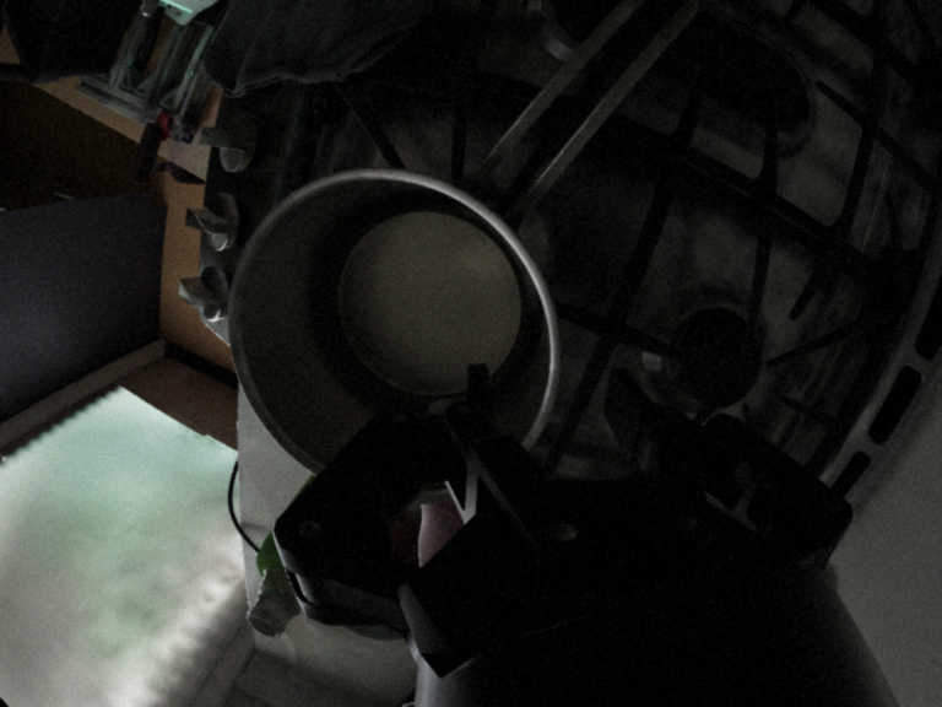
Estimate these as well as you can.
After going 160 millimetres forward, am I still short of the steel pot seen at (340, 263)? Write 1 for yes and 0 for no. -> 0
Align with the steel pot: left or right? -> Left.
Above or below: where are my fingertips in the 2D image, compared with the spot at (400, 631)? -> Above.
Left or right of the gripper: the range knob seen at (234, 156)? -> Left.
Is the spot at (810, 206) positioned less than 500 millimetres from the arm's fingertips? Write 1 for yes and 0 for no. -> 1
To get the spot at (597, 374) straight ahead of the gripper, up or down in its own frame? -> Down.
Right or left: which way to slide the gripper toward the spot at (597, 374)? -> Right.
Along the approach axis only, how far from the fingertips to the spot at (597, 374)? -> 109 millimetres.
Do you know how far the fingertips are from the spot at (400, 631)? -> 412 millimetres.
